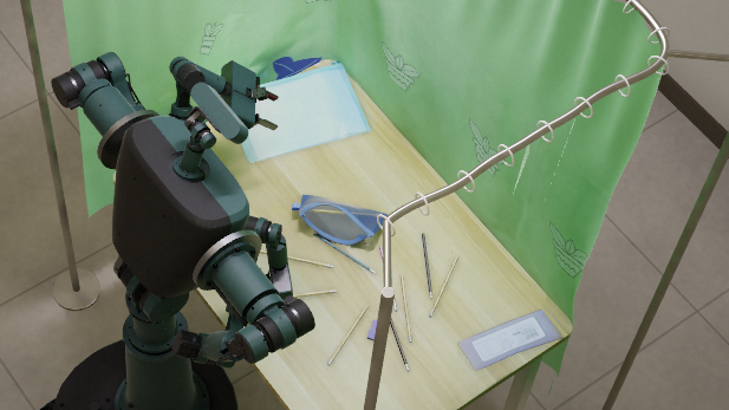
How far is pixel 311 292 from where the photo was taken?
3.692 metres

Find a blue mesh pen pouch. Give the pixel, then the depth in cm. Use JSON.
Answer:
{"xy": [337, 223], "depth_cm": 380.4}

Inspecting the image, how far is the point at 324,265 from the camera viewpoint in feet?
12.234

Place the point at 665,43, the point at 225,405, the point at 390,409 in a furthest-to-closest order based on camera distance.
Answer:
the point at 225,405 > the point at 390,409 > the point at 665,43

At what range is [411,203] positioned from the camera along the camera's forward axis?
8.376ft

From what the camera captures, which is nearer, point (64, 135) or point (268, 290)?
point (268, 290)

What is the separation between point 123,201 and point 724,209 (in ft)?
7.422

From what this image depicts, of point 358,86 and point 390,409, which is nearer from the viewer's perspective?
point 390,409

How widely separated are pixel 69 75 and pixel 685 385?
2.097m

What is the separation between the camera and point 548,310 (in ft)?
12.172

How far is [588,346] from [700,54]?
1864 mm

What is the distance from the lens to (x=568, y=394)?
4.417m

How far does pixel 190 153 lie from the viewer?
316.1 centimetres

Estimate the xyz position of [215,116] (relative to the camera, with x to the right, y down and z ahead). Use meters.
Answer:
(-0.307, -0.183, 3.114)

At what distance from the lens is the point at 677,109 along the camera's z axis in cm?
503.0

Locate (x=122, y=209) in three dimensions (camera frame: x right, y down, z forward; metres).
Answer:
(-0.531, 0.010, 3.311)

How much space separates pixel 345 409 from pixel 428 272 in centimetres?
42.7

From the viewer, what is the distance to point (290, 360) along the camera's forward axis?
11.759 ft
